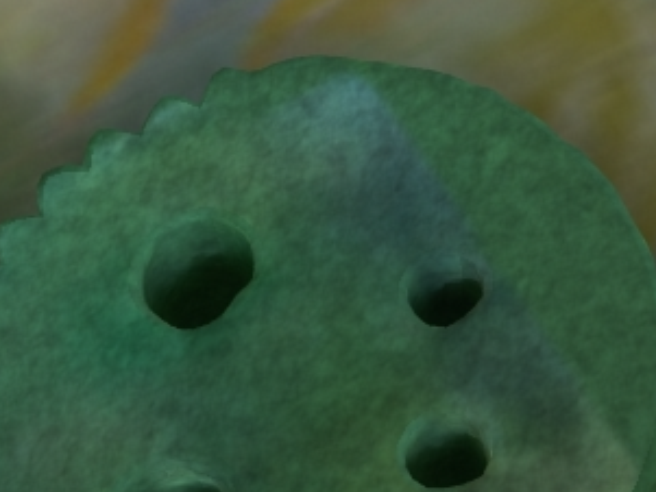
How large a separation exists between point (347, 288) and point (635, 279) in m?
0.035

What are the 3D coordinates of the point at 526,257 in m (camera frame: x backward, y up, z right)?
(-0.396, -0.001, 0.024)

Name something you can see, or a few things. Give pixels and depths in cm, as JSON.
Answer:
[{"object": "green round sponge", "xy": [192, 466], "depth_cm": 39.4}]

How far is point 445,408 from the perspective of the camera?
1.274 feet

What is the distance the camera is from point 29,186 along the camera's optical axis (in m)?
0.467

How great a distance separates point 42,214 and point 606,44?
85mm

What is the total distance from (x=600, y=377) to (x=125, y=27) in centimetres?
12.0

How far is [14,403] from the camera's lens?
15.91 inches

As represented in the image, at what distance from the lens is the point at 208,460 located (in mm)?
393

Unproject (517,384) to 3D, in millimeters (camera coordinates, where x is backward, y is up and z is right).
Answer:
(-387, -16, 22)

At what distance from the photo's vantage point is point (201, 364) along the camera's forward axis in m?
0.400

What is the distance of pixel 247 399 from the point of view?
0.396 metres

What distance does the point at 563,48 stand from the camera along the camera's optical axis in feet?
1.493

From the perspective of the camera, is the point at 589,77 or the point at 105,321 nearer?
the point at 105,321

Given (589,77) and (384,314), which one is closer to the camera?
(384,314)

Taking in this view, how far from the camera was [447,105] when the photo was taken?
1.345 feet
